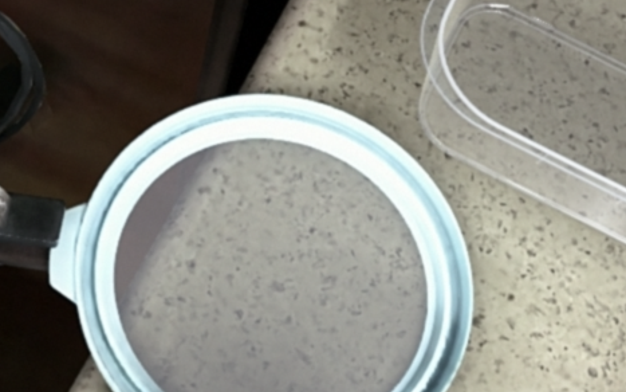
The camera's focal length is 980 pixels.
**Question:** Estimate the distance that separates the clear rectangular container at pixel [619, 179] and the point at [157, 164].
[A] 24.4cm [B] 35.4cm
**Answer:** [A] 24.4cm

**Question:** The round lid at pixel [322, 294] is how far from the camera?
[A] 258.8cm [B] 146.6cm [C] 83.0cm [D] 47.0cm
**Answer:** [D] 47.0cm

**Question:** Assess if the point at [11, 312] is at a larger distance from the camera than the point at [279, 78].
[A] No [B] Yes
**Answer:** [B] Yes

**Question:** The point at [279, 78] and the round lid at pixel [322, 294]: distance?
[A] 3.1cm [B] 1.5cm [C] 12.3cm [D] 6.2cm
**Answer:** [C] 12.3cm

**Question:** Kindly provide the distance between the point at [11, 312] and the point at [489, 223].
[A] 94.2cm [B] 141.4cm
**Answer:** [A] 94.2cm

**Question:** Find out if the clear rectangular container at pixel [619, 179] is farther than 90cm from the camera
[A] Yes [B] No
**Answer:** [B] No

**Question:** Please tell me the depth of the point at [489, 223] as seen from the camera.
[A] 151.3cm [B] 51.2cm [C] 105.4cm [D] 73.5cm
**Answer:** [B] 51.2cm

